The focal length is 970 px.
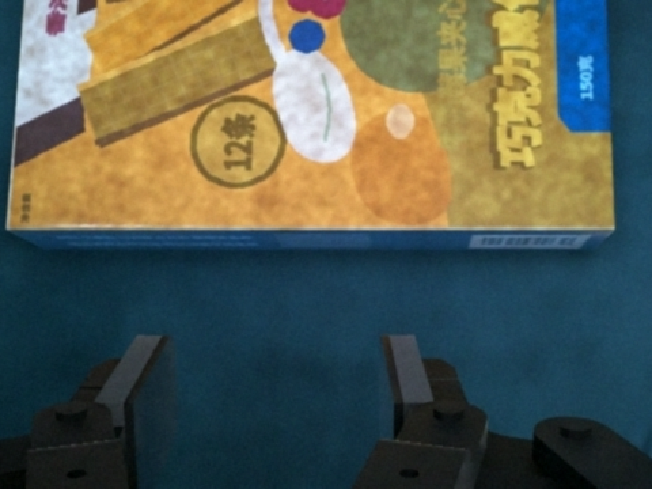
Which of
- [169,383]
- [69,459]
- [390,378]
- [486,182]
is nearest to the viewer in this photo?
[69,459]

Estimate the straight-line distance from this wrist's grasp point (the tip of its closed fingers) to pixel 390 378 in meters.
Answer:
0.03

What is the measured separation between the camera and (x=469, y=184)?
0.24 metres

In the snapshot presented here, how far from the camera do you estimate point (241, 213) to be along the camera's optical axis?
0.24m

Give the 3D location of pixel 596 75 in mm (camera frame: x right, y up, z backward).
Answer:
(67, 42, -242)

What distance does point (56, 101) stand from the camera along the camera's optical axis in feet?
0.83

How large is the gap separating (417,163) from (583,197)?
0.04 meters

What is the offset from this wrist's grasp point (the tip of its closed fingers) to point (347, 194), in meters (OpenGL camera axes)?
(0.015, 0.041, -0.050)

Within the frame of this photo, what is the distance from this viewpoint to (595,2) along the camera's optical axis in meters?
0.24

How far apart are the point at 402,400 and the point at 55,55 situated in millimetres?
147

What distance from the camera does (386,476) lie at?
0.12m

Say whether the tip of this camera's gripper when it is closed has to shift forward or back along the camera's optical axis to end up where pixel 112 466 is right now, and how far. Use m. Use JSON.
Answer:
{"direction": "back", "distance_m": 0.068}

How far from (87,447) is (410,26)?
15.5 centimetres

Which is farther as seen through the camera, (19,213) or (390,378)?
(19,213)

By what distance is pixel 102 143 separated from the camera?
0.25 m

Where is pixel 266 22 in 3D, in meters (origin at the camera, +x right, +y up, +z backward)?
(-0.015, 0.057, -0.252)

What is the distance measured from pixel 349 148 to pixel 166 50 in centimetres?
5.5

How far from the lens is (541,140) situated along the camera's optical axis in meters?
0.24

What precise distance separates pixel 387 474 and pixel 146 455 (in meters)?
0.06

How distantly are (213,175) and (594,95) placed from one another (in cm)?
9.7

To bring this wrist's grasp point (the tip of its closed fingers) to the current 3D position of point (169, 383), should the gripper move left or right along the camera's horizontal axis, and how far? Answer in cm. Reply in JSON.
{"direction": "left", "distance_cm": 2.1}

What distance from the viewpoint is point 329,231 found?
241 millimetres

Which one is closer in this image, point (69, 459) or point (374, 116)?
point (69, 459)

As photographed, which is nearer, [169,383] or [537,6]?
[169,383]

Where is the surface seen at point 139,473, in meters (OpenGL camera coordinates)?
(-0.031, -0.038, -0.163)

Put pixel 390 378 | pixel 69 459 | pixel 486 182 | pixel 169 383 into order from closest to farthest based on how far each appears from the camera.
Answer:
pixel 69 459 < pixel 390 378 < pixel 169 383 < pixel 486 182

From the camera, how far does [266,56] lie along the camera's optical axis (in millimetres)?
250
